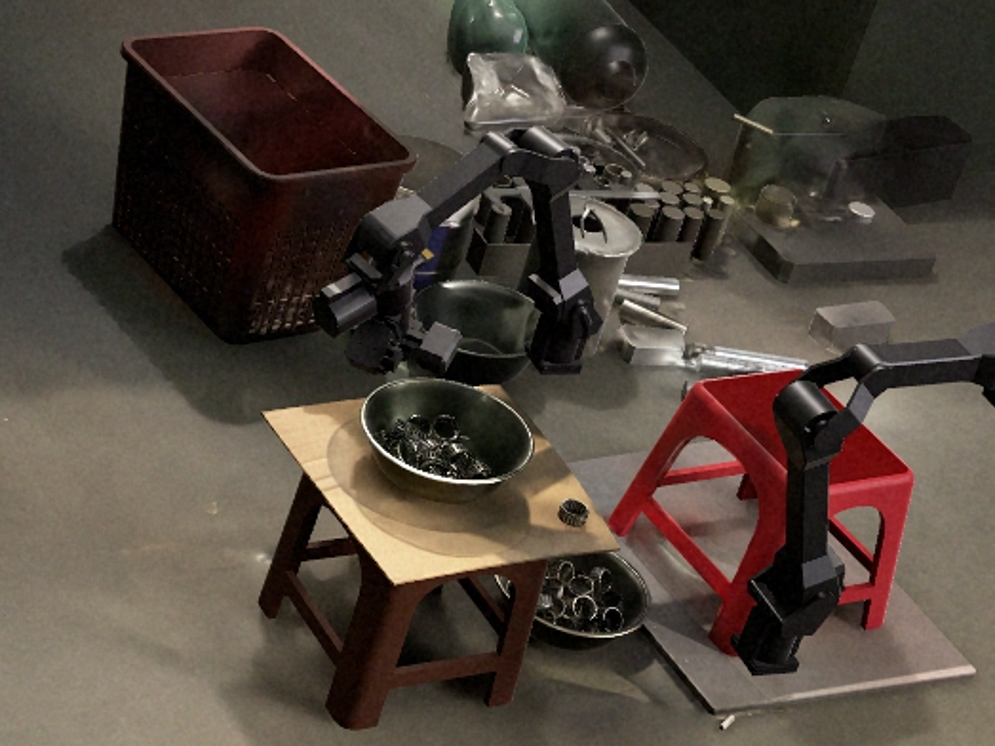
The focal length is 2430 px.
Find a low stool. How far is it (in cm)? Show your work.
Location: (381, 649)
Edges: (264, 579), (521, 670)
Size in the image = √((521 - 264)² + (670 - 579)²) = 273 px
Real size ≈ 33.9 cm
Depth = focal length × real size / size in the image = 2430 × 33.9 / 273 = 301.7 cm
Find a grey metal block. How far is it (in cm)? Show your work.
Location: (866, 324)
Edges: (808, 329), (894, 320)
Size in the image = √((894 - 808)² + (329 - 320)²) = 86 px
Real size ≈ 14.7 cm
Depth = focal length × real size / size in the image = 2430 × 14.7 / 86 = 415.4 cm
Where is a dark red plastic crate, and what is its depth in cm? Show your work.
Location: (198, 143)
Edges: (152, 266), (324, 70)
Size in the image = √((324 - 152)² + (266 - 70)²) = 261 px
Real size ≈ 39.6 cm
Depth = focal length × real size / size in the image = 2430 × 39.6 / 261 = 368.7 cm
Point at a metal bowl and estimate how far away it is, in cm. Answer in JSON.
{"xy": [383, 406], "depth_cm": 293.3}
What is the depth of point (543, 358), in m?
3.329
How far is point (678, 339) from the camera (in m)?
3.815
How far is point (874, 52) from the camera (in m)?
4.392
